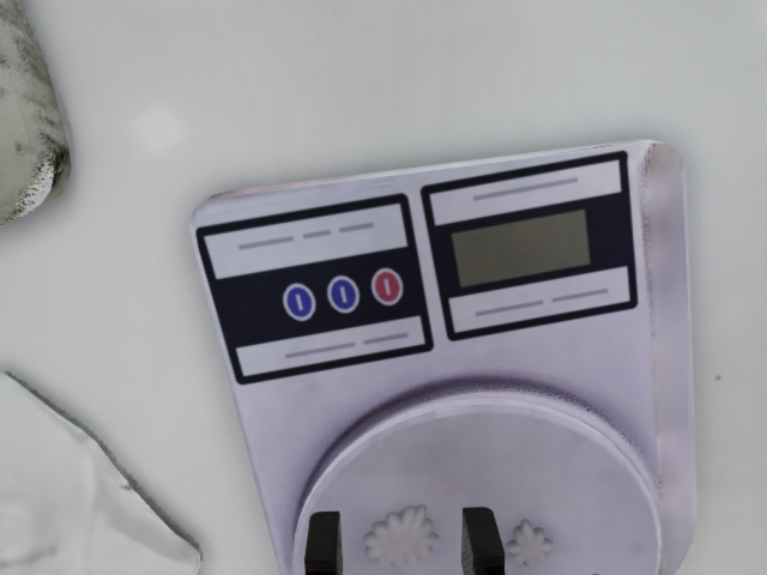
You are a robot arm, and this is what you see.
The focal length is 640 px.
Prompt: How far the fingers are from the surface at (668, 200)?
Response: ~14.1 centimeters

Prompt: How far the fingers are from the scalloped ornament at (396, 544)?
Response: ~6.7 centimeters

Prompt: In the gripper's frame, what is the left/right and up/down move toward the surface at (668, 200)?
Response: 9.3 centimeters right, then 7.7 centimeters up

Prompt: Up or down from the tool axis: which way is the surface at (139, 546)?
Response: down

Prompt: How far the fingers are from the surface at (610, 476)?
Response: ~9.5 centimeters

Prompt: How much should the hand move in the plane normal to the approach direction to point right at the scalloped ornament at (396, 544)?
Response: 0.1 centimeters right, then 4.4 centimeters down

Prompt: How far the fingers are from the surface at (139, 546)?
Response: ~14.2 centimeters

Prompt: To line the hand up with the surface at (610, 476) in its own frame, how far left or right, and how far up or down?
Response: 7.7 centimeters right, then 1.8 centimeters down

